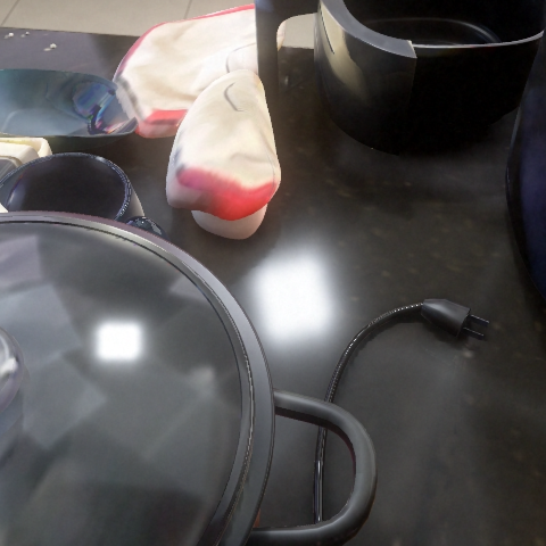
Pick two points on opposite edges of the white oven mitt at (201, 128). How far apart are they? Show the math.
Actual size ~ 9.8 cm
Opposite edges: (147, 137), (269, 117)
Size in pixels = sqrt((269 - 147)**2 + (137 - 117)**2) = 124 px
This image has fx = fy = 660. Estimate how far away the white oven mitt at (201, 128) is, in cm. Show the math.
Depth = focal length * actual size / size in pixels = 660 * 9.8 / 124 = 52.2 cm
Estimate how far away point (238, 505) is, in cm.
21.7
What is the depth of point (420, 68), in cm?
50.9
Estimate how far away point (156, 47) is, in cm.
60.8
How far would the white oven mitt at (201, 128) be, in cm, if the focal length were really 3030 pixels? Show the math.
Depth = focal length * actual size / size in pixels = 3030 * 9.8 / 124 = 239.5 cm
